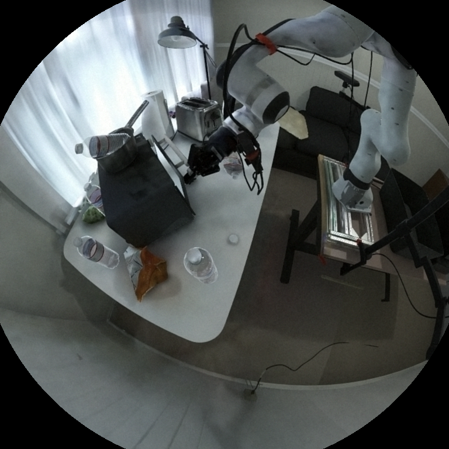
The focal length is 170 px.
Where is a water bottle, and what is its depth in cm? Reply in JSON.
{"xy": [204, 271], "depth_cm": 34.1}
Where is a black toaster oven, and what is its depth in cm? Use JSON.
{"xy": [136, 202], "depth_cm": 36.7}
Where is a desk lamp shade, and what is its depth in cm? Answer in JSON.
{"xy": [175, 42], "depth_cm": 52.1}
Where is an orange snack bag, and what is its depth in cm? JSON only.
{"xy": [141, 259], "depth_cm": 43.9}
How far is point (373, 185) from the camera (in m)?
0.68
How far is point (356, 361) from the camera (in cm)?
76.7
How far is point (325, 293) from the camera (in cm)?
109.3
